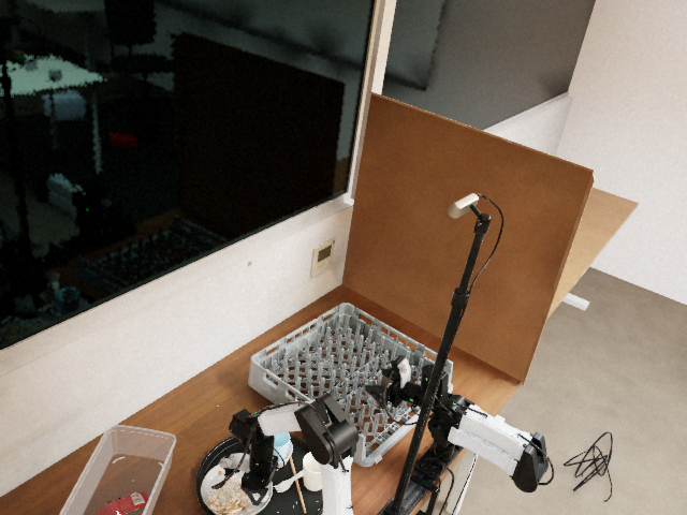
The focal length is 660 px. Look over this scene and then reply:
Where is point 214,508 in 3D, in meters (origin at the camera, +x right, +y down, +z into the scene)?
(-0.327, 0.634, 1.669)

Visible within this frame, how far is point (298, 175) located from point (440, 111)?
0.972 m

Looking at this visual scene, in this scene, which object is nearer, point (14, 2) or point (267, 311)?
point (14, 2)

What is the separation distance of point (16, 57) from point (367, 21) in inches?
47.96

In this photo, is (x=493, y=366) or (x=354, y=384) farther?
(x=493, y=366)

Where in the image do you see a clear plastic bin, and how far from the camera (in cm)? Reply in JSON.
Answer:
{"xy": [110, 464], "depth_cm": 175.3}

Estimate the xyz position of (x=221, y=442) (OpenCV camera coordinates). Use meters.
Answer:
(-0.340, 0.516, 1.839)

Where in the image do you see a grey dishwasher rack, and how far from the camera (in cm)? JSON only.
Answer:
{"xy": [287, 352], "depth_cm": 219.1}

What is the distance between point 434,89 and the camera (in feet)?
9.091

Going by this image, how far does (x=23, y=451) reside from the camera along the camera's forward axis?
1629mm

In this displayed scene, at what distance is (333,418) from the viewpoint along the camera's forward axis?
143.5 cm

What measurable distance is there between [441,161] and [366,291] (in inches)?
25.85

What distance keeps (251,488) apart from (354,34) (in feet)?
4.679

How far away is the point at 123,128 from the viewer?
5.094ft

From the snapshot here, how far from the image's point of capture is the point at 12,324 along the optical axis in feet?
4.978

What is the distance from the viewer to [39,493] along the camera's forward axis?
1.653m

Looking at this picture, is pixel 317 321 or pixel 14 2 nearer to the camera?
pixel 14 2

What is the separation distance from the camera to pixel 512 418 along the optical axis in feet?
10.531

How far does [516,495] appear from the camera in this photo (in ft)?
9.198
